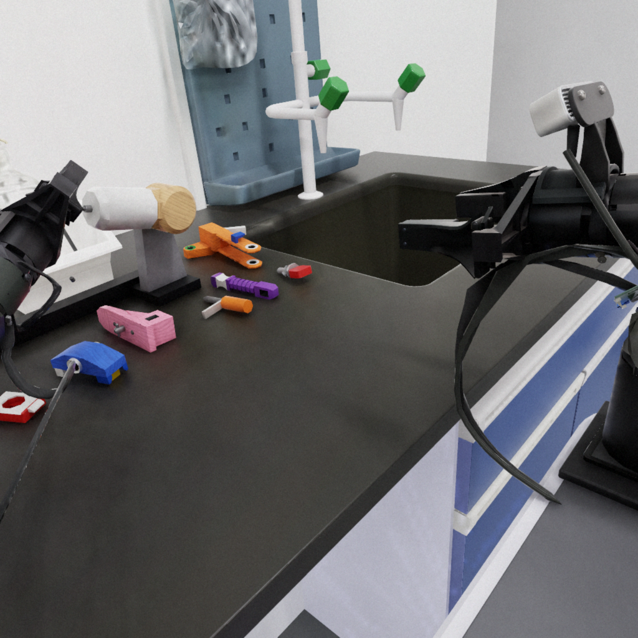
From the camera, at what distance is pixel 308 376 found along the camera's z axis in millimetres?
555

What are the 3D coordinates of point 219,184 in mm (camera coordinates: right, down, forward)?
(-196, -265, 1084)

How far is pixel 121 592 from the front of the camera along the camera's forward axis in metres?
0.35

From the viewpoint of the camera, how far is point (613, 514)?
0.39 metres

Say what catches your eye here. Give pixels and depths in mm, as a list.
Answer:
- blue arched block (98,366): 555 mm
- rig (176,210): 663 mm
- white faceted cylinder (106,201): 596 mm
- purple ribbed rod (253,288): 726 mm

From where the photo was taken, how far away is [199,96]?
1.04 meters

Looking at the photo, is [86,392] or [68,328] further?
[68,328]

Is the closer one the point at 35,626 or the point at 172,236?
the point at 35,626

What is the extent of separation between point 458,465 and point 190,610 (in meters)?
0.38

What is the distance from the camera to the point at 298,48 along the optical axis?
101.6 centimetres

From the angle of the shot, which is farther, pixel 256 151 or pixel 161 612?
pixel 256 151

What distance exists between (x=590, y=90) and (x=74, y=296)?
2.037ft

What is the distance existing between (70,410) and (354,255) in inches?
32.43

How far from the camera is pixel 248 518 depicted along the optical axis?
0.40 meters

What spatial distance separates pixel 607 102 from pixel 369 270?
3.095ft

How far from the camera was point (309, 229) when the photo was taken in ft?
3.69

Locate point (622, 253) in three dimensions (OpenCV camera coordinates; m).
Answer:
(0.197, -0.042, 0.358)

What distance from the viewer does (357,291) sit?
722mm
